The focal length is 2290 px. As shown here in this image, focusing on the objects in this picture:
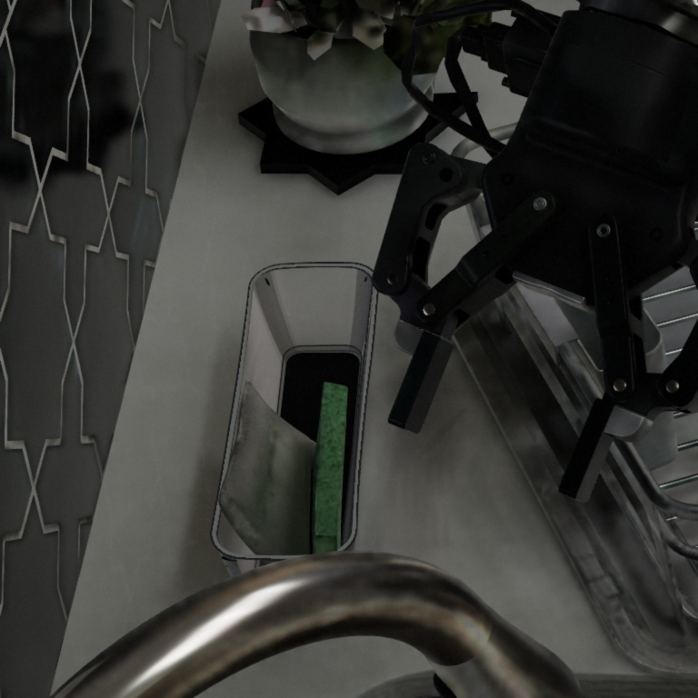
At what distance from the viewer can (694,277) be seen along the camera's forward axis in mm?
827

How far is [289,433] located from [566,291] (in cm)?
44.1

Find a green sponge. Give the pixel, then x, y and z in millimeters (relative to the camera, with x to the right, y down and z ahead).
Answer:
(332, 422), at (-9, 39, 1213)

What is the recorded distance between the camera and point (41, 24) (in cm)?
115.8

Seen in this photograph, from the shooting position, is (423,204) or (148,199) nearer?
(423,204)

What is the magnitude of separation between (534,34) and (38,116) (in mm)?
318

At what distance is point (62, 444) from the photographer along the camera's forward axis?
47.70 inches

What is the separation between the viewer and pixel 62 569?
3.987 ft

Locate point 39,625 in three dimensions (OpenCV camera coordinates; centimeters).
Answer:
(-15.8, 14.1, 117.1)

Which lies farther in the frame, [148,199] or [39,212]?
[148,199]

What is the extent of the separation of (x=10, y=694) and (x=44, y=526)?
0.098 m

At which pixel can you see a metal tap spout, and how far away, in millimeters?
[184,643], 716 millimeters

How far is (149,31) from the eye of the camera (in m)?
1.410

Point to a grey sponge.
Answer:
(276,504)

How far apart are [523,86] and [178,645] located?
1.117 feet

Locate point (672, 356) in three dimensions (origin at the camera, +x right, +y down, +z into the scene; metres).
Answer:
(0.189, 0.005, 1.338)

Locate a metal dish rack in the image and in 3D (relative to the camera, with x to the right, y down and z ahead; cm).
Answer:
(645,483), at (14.2, 6.4, 109.4)

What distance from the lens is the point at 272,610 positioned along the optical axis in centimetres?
73.0

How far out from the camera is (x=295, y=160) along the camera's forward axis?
1.490m

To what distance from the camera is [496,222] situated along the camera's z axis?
2.812 ft

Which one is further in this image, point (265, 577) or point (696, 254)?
point (696, 254)
